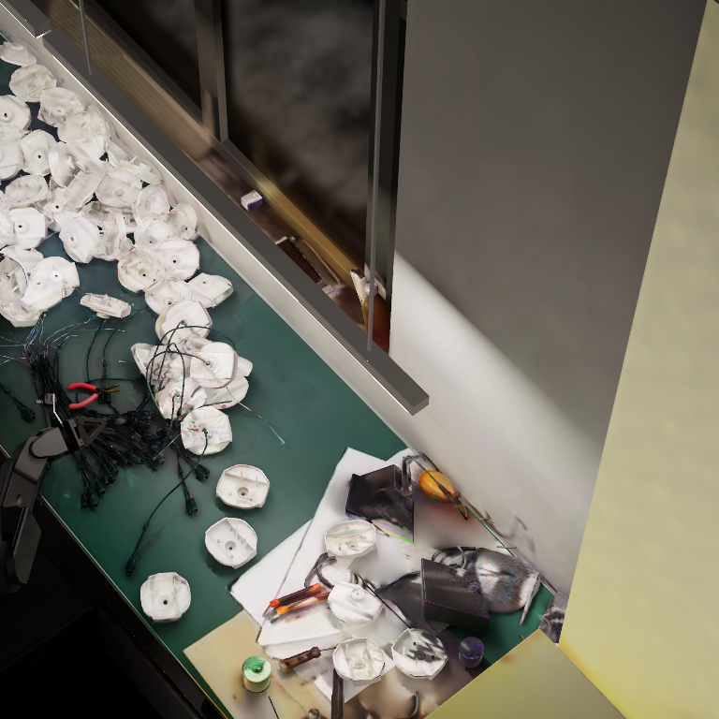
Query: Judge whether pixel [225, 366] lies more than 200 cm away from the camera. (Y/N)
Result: Y
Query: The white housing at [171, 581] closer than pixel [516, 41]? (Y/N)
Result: N
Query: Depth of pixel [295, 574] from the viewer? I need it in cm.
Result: ~421 cm
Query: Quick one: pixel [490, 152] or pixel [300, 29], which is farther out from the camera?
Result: pixel [300, 29]
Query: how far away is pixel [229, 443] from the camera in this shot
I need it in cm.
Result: ~439 cm
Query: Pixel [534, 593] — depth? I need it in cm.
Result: ~418 cm
